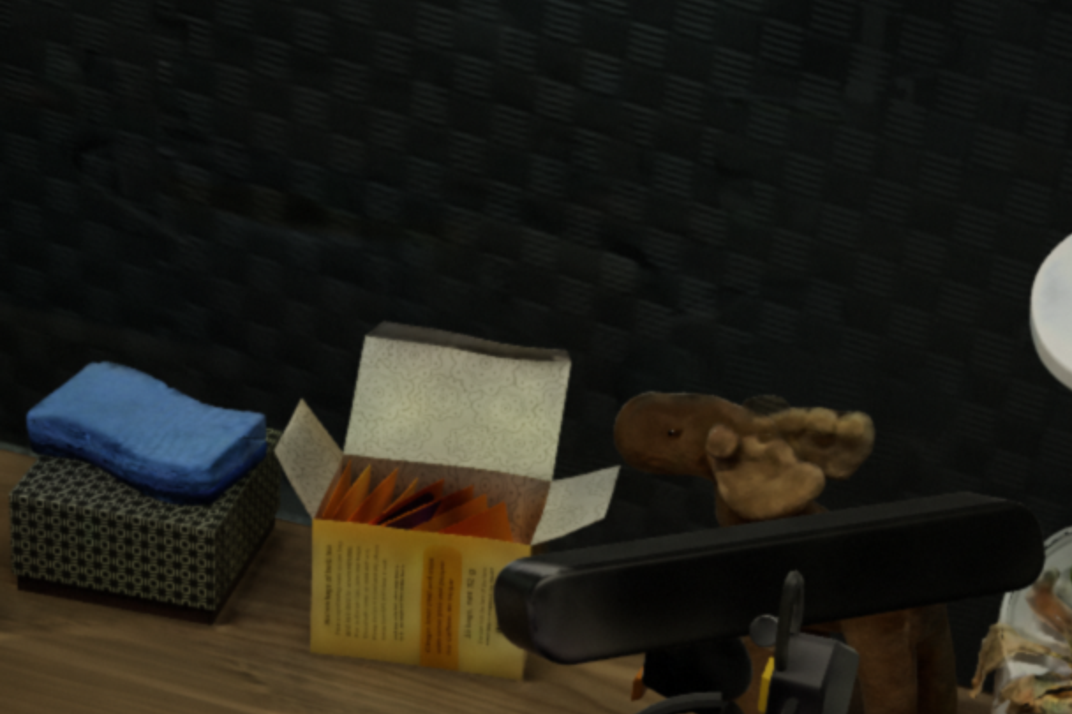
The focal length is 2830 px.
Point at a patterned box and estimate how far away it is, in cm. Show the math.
Location: (163, 540)
Edges: (10, 527), (273, 518)
Size in pixels = √((273 - 10)² + (527 - 518)²) = 263 px
Actual size ≈ 14.1 cm
Distance from the camera = focal length · actual size / size in pixels = 2830 · 14.1 / 263 = 151.7 cm
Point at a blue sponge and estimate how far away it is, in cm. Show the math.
Location: (99, 409)
Edges: (44, 398), (250, 471)
Size in pixels = √((250 - 44)² + (471 - 398)²) = 219 px
Actual size ≈ 11.5 cm
Distance from the camera = focal length · actual size / size in pixels = 2830 · 11.5 / 219 = 148.6 cm
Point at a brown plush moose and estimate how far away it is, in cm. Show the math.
Location: (750, 452)
Edges: (622, 457), (860, 464)
Size in pixels = √((860 - 622)² + (464 - 457)²) = 238 px
Actual size ≈ 11.8 cm
Distance from the camera = focal length · actual size / size in pixels = 2830 · 11.8 / 238 = 140.3 cm
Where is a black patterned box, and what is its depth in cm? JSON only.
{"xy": [85, 593], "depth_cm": 145.4}
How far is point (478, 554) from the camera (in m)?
1.40
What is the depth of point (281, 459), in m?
1.40
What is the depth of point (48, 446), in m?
1.46
